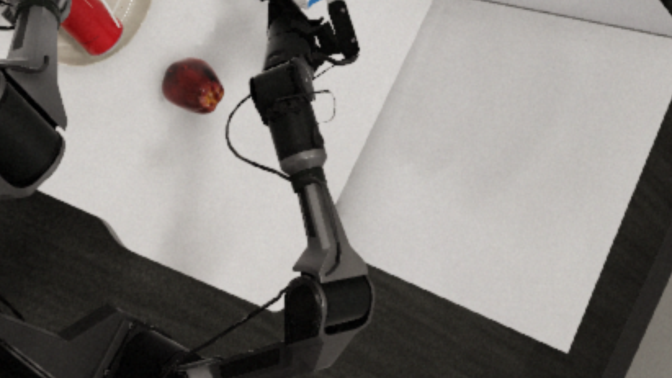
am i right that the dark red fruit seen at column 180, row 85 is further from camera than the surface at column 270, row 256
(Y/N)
N.
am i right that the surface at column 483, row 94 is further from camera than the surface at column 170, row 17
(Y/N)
Y.
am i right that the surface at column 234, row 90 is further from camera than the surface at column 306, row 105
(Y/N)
Y.
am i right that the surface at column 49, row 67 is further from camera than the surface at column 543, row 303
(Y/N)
N.
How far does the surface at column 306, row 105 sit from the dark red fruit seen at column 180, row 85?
0.8 ft.
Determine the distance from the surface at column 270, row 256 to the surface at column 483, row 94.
1.4 ft.
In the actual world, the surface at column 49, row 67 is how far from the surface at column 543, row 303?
2.9 ft.
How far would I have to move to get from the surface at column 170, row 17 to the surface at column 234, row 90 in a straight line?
0.5 ft.
